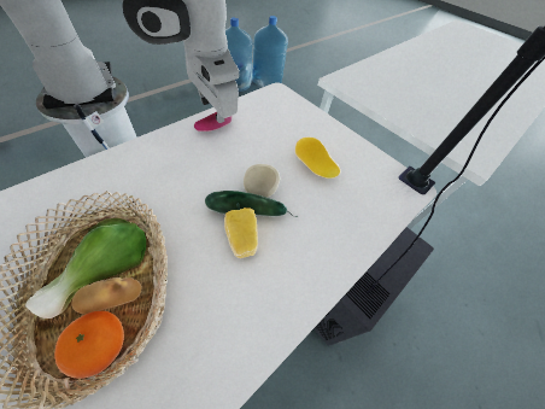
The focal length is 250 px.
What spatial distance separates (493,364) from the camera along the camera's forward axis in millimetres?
1130

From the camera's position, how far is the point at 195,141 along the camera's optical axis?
64.0 cm

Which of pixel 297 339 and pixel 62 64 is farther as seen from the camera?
pixel 62 64

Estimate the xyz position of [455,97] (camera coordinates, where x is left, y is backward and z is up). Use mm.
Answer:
(-660, -916, 393)

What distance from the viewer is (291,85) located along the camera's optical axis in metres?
2.249

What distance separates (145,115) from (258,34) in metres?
1.078

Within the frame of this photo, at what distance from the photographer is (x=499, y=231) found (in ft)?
5.104

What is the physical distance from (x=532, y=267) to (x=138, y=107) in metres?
2.715

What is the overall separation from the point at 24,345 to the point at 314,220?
50.7cm

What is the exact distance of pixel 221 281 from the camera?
0.446 metres

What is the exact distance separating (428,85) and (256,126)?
2.357 feet

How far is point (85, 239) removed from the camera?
400 mm

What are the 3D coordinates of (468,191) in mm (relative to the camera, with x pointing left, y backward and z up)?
(-1313, -1720, 96)

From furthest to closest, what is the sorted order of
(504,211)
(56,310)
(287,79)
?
(287,79) > (504,211) > (56,310)

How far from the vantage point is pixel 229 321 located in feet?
1.353

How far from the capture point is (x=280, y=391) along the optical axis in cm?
98.1

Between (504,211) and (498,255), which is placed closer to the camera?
(498,255)
